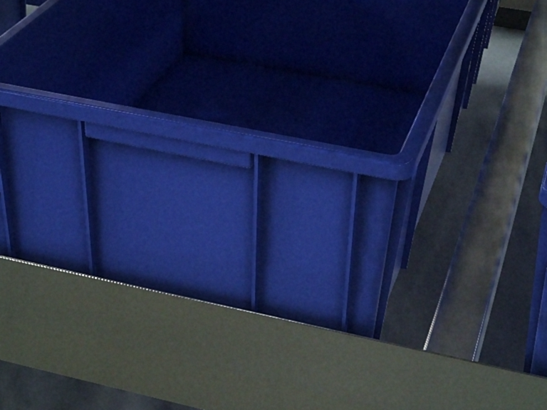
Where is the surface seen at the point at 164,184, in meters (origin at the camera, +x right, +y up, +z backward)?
(-0.083, 0.016, -0.901)

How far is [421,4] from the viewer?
1259mm

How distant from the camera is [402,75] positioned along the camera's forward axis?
4.273ft

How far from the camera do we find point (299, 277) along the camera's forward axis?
2.983ft

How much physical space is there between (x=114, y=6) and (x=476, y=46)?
38.5cm

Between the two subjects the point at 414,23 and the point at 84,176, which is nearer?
the point at 84,176

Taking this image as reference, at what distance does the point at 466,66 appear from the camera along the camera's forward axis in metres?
1.149

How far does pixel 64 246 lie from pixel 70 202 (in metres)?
0.046

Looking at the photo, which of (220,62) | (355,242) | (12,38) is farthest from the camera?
(220,62)

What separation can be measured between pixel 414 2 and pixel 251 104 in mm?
207

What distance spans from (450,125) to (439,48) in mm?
127

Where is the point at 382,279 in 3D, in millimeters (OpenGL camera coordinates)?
(83, -57, -898)

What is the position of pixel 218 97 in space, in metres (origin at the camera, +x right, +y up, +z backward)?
(-0.060, 0.117, -1.274)

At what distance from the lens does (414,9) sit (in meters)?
1.264

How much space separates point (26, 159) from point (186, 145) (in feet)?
0.483

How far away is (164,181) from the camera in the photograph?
2.949ft

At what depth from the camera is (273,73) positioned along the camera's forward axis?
133.2 centimetres

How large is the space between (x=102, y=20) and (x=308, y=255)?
375mm

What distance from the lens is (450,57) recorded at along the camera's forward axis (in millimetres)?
975

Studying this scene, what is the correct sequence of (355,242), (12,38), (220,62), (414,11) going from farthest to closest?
1. (220,62)
2. (414,11)
3. (12,38)
4. (355,242)

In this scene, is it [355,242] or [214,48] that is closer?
[355,242]

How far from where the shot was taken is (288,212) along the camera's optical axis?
2.886 feet
